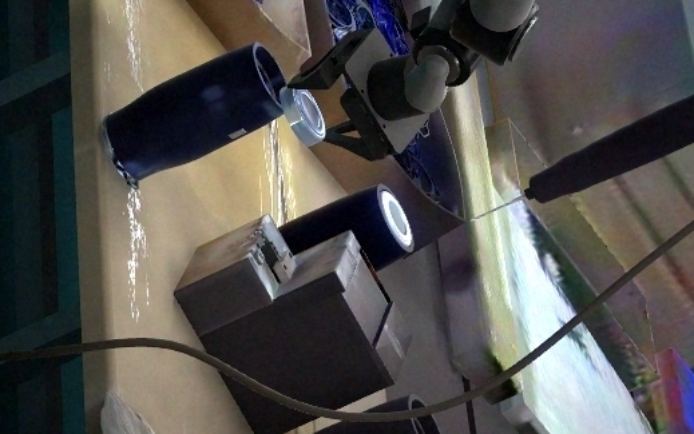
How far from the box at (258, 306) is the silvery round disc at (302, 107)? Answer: 0.21 m.
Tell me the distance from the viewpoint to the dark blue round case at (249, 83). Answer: 3.67 m.
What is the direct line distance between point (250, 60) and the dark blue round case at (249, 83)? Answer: 0.02 m.
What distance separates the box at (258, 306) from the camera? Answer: 3.72 m.
